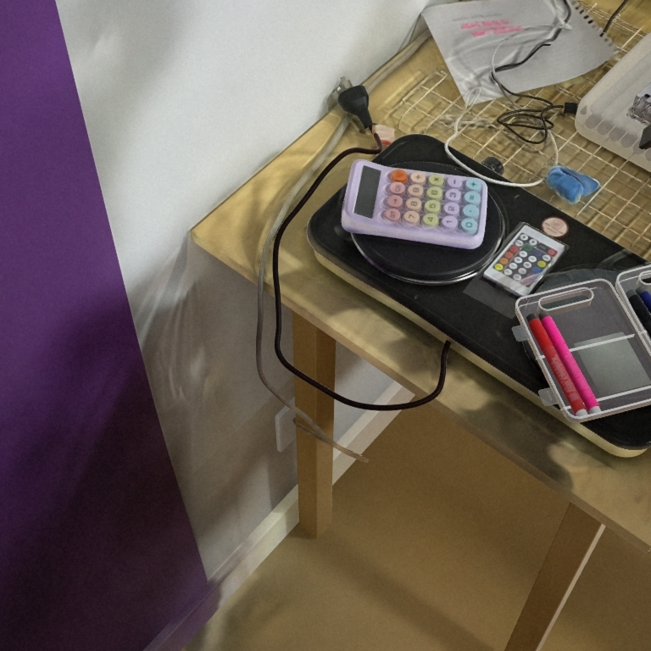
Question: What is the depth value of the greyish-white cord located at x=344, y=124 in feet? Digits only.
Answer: 4.1

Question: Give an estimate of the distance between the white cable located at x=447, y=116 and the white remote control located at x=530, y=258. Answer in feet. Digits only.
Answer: 0.8

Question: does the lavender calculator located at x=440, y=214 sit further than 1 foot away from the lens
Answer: Yes

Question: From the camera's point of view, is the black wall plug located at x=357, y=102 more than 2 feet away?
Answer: Yes

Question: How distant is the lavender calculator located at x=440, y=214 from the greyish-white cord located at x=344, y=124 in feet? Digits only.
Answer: 0.8

